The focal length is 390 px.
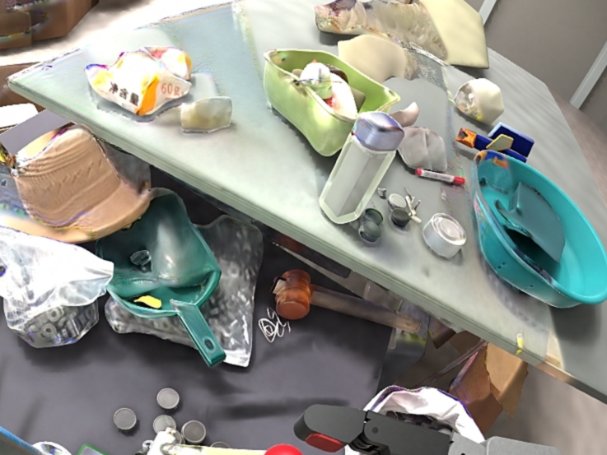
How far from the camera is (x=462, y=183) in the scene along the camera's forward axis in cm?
80.4

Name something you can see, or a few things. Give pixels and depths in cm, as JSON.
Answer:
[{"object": "green hand press", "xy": [6, 450], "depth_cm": 14.1}, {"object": "white plastic bag", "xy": [35, 283], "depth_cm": 45.3}, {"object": "snack bag", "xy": [154, 89], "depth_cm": 62.6}, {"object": "short white cylinder", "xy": [441, 236], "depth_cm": 60.6}]

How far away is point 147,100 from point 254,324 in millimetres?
432

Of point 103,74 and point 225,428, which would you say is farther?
point 103,74

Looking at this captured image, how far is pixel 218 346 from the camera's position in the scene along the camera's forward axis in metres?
0.489

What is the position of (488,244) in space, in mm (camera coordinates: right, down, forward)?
(318, 29, 616)

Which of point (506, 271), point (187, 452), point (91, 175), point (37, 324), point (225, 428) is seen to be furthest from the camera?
point (506, 271)

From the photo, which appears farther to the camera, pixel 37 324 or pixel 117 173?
pixel 117 173

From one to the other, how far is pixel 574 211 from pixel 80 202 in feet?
3.345

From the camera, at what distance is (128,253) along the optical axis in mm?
590

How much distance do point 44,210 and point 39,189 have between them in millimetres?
35

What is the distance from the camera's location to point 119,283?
0.553 meters

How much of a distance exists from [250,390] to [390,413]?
0.259 meters

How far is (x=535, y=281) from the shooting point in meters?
0.570

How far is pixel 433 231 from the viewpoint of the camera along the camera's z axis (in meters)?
0.617

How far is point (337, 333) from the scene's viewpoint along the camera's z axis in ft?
2.262

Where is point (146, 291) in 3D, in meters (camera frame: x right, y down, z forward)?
(-0.247, 0.102, 0.572)

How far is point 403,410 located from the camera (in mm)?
621
